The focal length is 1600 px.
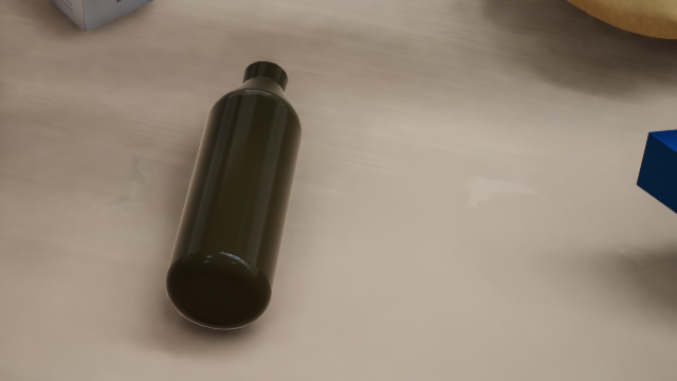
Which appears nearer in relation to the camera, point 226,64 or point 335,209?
point 335,209

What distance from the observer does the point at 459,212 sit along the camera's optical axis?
101.8cm

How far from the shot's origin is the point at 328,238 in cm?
99.7

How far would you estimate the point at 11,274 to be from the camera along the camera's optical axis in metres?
0.966

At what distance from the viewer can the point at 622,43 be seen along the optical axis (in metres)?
1.145

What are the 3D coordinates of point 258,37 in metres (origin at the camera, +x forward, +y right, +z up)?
(1.134, -0.057, 0.108)

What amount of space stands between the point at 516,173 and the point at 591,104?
9.1 centimetres

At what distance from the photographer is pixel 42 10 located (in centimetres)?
114.7

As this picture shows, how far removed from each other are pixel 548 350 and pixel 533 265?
68 mm

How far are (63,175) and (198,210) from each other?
0.449 feet

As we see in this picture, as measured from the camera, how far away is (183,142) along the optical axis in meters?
1.054

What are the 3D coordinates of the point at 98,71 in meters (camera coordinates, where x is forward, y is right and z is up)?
(1.102, -0.165, 0.082)

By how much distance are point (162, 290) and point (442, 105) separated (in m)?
0.249

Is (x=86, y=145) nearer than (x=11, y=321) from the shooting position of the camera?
No

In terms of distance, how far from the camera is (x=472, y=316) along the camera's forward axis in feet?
3.137

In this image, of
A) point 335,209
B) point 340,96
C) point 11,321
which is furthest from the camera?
point 340,96

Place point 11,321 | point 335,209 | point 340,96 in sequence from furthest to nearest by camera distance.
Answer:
point 340,96
point 335,209
point 11,321

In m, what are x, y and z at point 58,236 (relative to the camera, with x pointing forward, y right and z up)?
(0.990, -0.173, -0.029)

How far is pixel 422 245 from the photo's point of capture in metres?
0.997

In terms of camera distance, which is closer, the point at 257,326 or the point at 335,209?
the point at 257,326

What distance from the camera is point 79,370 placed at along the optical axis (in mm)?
916

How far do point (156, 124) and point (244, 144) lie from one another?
4.77 inches

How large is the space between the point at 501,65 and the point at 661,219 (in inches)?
6.85
